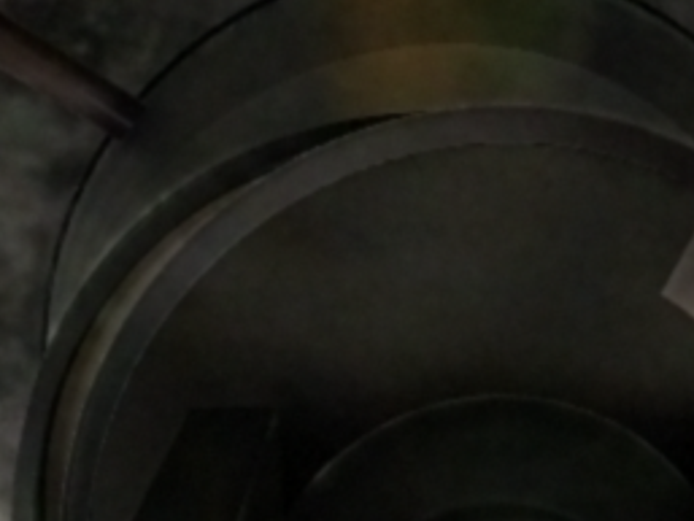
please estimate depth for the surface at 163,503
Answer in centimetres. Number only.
9.9
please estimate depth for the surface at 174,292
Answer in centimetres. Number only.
12.8
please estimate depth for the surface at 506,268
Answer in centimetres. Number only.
12.2
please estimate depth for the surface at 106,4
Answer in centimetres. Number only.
30.2
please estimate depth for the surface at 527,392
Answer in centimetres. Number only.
12.1
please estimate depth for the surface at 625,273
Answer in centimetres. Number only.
12.1
